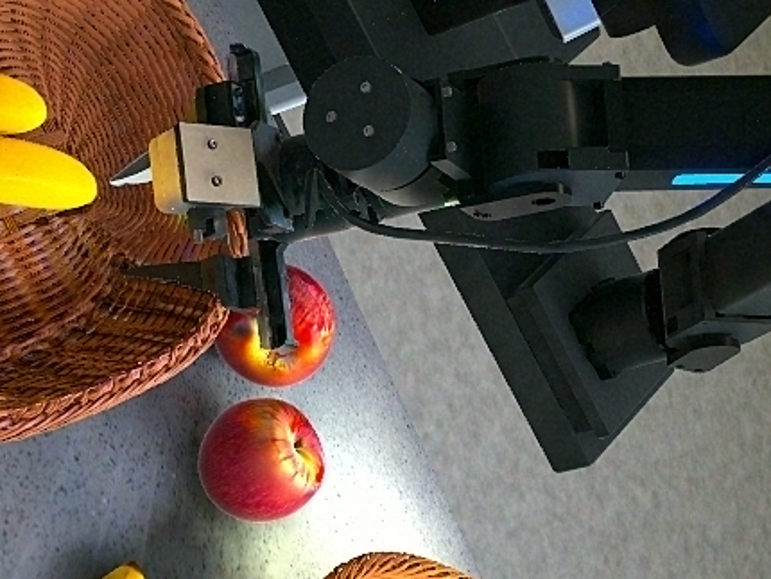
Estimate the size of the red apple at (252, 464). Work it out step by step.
Real size ~ 7.7 cm
Edges: (204, 488), (315, 433)
Size in pixels = sqrt((315 - 204)**2 + (488 - 433)**2) = 124 px
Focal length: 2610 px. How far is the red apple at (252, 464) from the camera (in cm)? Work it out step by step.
Depth = focal length * real size / size in pixels = 2610 * 7.7 / 124 = 162.1 cm
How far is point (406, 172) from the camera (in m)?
1.343
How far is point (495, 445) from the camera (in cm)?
312.9
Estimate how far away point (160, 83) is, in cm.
159.8
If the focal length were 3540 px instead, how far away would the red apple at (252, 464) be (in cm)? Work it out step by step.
Depth = focal length * real size / size in pixels = 3540 * 7.7 / 124 = 219.8 cm
